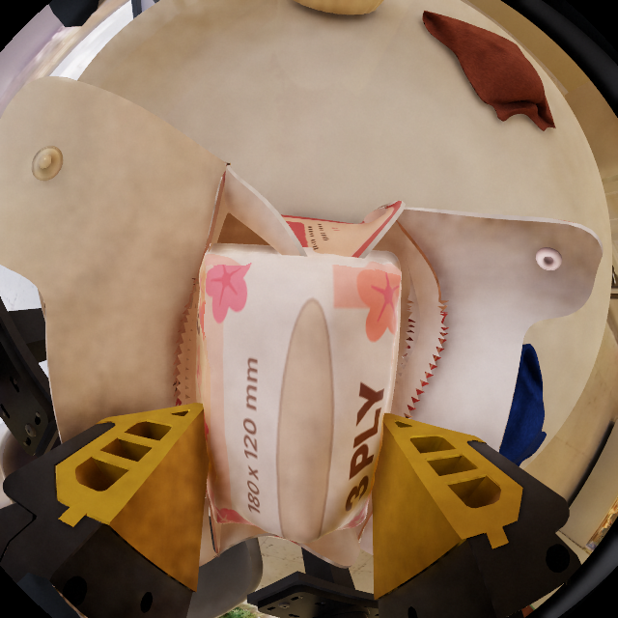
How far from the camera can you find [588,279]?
0.212 ft

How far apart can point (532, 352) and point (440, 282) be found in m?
0.103

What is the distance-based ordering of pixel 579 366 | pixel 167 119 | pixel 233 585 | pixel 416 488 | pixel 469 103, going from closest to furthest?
pixel 416 488
pixel 167 119
pixel 469 103
pixel 579 366
pixel 233 585

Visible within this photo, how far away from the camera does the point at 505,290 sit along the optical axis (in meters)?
0.096

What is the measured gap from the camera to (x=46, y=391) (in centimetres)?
13.7

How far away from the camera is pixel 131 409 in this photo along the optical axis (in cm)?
7.8

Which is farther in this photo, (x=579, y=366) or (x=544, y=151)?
(x=579, y=366)

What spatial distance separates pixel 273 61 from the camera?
0.513 ft

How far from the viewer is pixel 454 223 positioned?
89mm

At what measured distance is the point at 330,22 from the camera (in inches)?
6.24

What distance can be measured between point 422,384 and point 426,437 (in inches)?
1.96

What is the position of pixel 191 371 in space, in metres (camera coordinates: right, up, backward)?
(-0.051, -0.027, -0.110)

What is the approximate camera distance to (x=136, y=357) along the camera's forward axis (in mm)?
82

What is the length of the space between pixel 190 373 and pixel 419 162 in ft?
0.667

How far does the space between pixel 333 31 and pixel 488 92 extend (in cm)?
16.1

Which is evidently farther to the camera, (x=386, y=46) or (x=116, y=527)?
(x=386, y=46)

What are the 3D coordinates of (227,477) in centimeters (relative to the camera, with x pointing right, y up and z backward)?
(-2.3, -4.8, -6.7)
